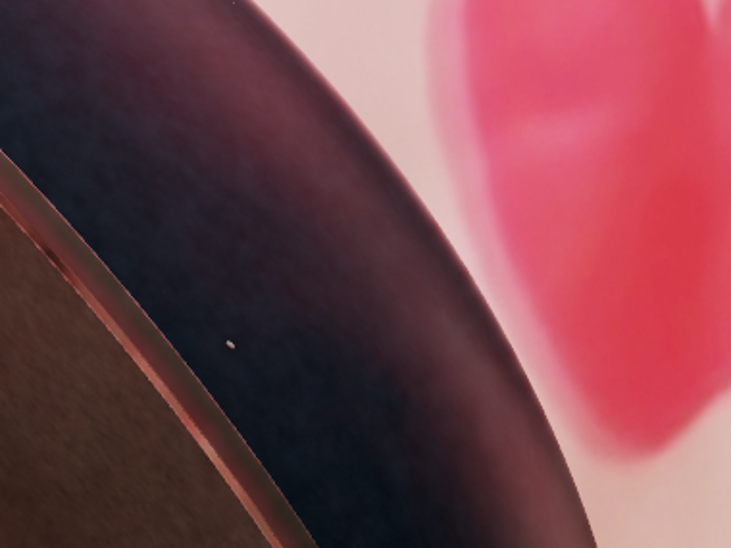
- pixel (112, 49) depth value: 49 cm
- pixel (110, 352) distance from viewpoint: 65 cm
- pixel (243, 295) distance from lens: 48 cm
